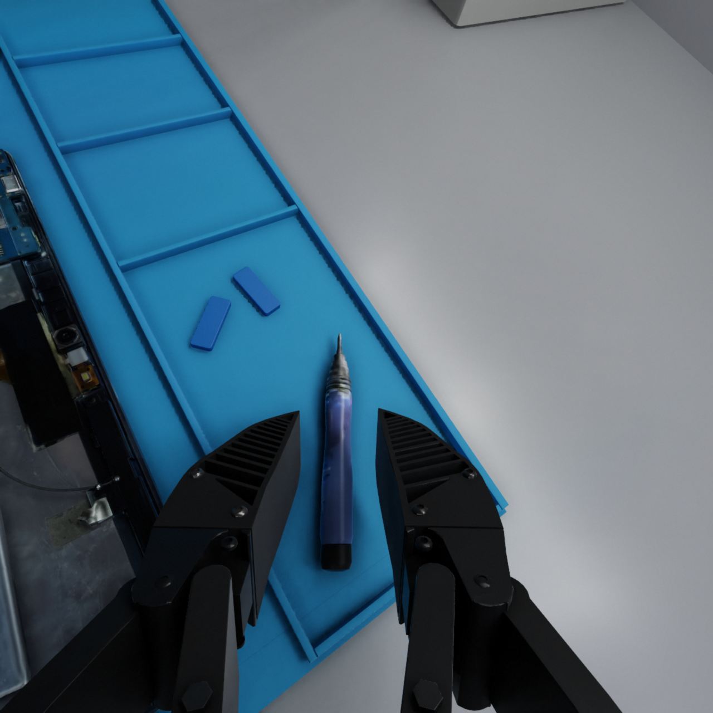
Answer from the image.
Input: Along the viewing direction, how far away is the spot at pixel (37,158), in cm? Return JSON.
Output: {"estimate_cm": 20.4}
Input: Along the viewing direction, how far away is the blue handled precision screwdriver located at (342,478), in cm? Return JSON.
Output: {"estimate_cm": 16.0}
Input: Along the viewing direction, how far away is the spot at pixel (133,49), in cm? Return JSON.
Output: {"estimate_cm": 24.5}
Input: Along the viewing direction, how far away is the spot at pixel (199,538), in cm? Return JSON.
Output: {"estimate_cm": 9.2}
Input: Along the viewing direction, how far away is the spot at pixel (128,6), in cm? Return JSON.
Output: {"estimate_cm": 26.1}
Input: Along the viewing direction, how far away is the spot at pixel (94,599), in cm? Return JSON.
Output: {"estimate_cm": 13.4}
Input: which one is more distant the spot at pixel (155,61) or the spot at pixel (513,591)
Return JSON.
Output: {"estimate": "spot at pixel (155,61)"}
